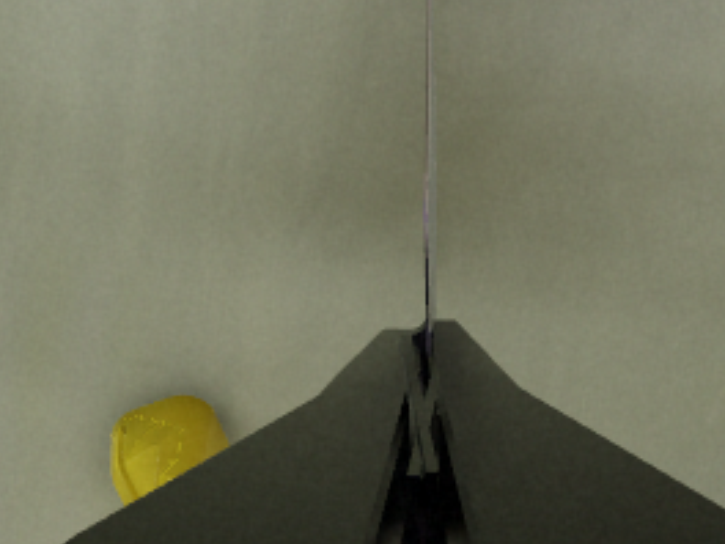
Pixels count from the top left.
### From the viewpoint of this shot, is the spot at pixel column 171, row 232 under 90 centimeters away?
yes

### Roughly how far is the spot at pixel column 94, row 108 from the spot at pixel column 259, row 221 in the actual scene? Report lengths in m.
0.045 meters

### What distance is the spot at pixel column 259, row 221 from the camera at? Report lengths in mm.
410 millimeters

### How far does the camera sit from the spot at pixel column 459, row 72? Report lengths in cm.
39.4 centimeters

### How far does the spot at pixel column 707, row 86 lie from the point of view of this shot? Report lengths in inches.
15.5 inches

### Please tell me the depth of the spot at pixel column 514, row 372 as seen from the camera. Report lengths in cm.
42.3 centimeters

